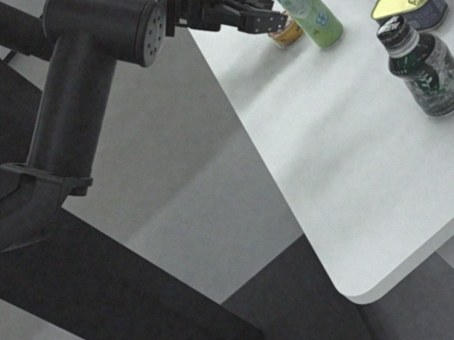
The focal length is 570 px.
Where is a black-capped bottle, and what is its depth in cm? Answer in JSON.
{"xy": [424, 69], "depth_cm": 64.5}
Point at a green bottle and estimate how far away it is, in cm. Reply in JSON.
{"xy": [299, 2], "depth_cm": 92.0}
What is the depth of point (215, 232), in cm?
241.3
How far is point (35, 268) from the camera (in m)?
1.127
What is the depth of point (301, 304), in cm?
152.5
